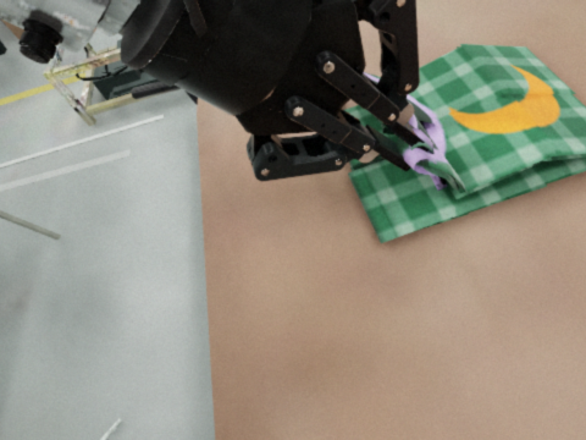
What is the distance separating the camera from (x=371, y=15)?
18.2 centimetres

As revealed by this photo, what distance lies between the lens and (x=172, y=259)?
1.290 m

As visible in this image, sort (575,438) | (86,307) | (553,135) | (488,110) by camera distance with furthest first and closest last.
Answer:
1. (86,307)
2. (488,110)
3. (553,135)
4. (575,438)

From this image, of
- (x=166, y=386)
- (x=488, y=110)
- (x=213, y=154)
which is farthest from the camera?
(x=166, y=386)

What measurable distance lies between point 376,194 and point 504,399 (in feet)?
0.598

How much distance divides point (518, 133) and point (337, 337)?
0.224 m

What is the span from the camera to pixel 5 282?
4.626 ft

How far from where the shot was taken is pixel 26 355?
122.7cm

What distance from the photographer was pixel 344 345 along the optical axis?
28.6 cm

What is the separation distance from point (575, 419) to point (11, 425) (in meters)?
1.348

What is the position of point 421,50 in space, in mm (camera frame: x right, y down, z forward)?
(154, -202, 451)

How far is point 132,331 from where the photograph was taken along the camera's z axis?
118.0cm

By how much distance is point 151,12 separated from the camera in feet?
0.498

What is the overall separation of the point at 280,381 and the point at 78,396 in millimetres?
1064

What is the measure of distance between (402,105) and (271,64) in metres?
0.101

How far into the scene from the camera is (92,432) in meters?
1.046

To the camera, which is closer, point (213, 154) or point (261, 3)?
point (261, 3)

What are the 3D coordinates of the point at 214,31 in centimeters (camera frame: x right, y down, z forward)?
(-2.9, -7.0, 14.7)

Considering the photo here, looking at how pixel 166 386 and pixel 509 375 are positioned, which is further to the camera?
pixel 166 386

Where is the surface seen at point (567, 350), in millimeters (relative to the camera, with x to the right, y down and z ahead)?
(184, 87, 245)

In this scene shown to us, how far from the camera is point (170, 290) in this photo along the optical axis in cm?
122.7

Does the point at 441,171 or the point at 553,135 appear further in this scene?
the point at 553,135

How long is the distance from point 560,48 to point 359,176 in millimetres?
277
